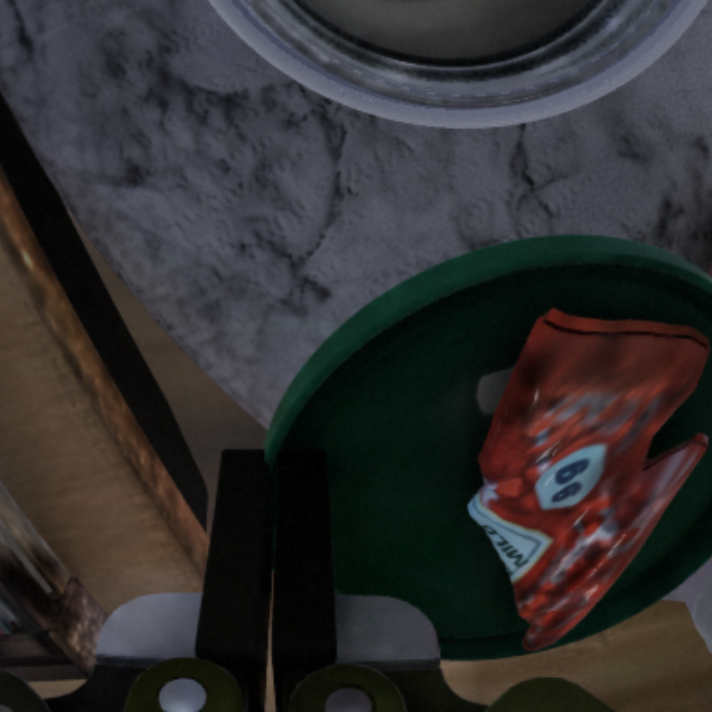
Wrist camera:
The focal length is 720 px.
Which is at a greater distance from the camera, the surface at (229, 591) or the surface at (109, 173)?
the surface at (109, 173)
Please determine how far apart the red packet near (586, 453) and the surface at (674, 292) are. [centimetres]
2.6 centimetres
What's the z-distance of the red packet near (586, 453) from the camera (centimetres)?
9.7 centimetres
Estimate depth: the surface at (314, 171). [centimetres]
27.4 centimetres
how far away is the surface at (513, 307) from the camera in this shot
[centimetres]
9.2 centimetres
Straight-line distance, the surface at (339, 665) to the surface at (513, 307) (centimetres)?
4.9 centimetres
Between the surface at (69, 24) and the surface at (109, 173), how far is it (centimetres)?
6.3 centimetres
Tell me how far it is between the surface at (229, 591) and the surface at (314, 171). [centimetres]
21.8 centimetres
